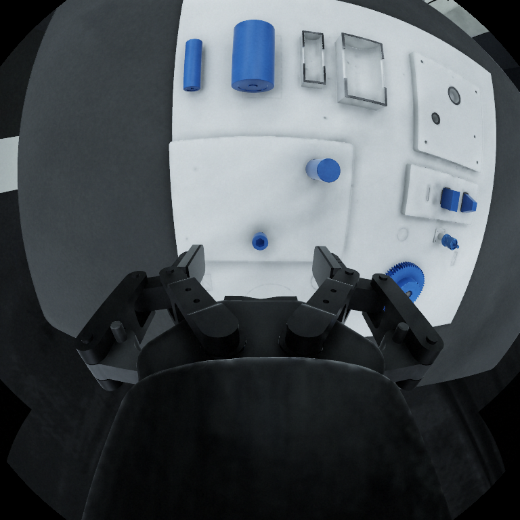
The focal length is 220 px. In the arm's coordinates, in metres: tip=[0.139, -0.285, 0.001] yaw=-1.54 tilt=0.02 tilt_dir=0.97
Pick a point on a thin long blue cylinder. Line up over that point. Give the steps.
Thin long blue cylinder: pixel (193, 45)
Where the gripper would land: (259, 244)
Gap right in the picture ≈ -0.058 m
Gap up in the picture ≈ 0.175 m
Picture right, in the arm's axes = (cos(yaw), sin(yaw)) = (cos(-1.54), sin(-1.54)) = (0.031, -1.000)
Picture up, in the arm's axes = (-sin(yaw), cos(yaw)) = (1.000, 0.031)
Move = gap right × picture right + gap up × picture up = -0.058 × (0.031, -1.000) + 0.175 × (1.000, 0.031) = (0.173, 0.063) m
Goal = tip + move = (0.139, -0.285) + (0.173, 0.063) = (0.312, -0.222) m
Distance to move = √(0.173² + 0.063²) = 0.184 m
Lined up already (within 0.02 m)? 0.184 ≥ 0.02, so no
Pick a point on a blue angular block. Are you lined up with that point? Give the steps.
Blue angular block: pixel (448, 196)
Where the gripper would land: (259, 244)
Gap right in the picture ≈ 0.189 m
Gap up in the picture ≈ 0.057 m
Picture right, in the arm's axes = (cos(yaw), sin(yaw)) = (cos(-1.54), sin(-1.54)) = (0.031, -1.000)
Picture up, in the arm's axes = (-sin(yaw), cos(yaw)) = (1.000, 0.031)
Move = gap right × picture right + gap up × picture up = 0.189 × (0.031, -1.000) + 0.057 × (1.000, 0.031) = (0.063, -0.187) m
Goal = tip + move = (0.139, -0.285) + (0.063, -0.187) = (0.202, -0.472) m
Distance to move = √(0.063² + (-0.187)²) = 0.197 m
Lined up (within 0.02 m)? 0.197 ≥ 0.02, so no
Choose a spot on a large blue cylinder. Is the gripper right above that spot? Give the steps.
Large blue cylinder: pixel (254, 48)
Where the gripper would land: (259, 244)
Gap right in the picture ≈ -0.006 m
Gap up in the picture ≈ 0.155 m
Picture right, in the arm's axes = (cos(yaw), sin(yaw)) = (cos(-1.54), sin(-1.54)) = (0.031, -1.000)
Picture up, in the arm's axes = (-sin(yaw), cos(yaw)) = (1.000, 0.031)
Move = gap right × picture right + gap up × picture up = -0.006 × (0.031, -1.000) + 0.155 × (1.000, 0.031) = (0.155, 0.011) m
Goal = tip + move = (0.139, -0.285) + (0.155, 0.011) = (0.294, -0.274) m
Distance to move = √(0.155² + 0.011²) = 0.155 m
Lined up (within 0.02 m)? 0.155 ≥ 0.02, so no
